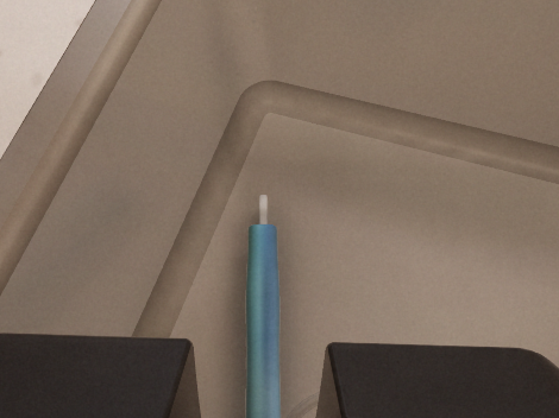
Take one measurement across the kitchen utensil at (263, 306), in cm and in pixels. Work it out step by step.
True size: about 1.0 cm
Edges: (245, 306), (280, 306)
Apparent size = 280 - 245 = 35 px
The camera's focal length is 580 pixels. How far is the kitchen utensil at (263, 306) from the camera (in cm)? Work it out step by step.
Depth = focal length * true size / apparent size = 580 * 1.0 / 35 = 16.6 cm
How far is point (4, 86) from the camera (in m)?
0.141
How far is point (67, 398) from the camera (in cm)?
4.2
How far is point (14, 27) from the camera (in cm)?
14.9
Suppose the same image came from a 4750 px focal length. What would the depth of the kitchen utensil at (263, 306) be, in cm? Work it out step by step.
Depth = focal length * true size / apparent size = 4750 * 1.0 / 35 = 135.7 cm
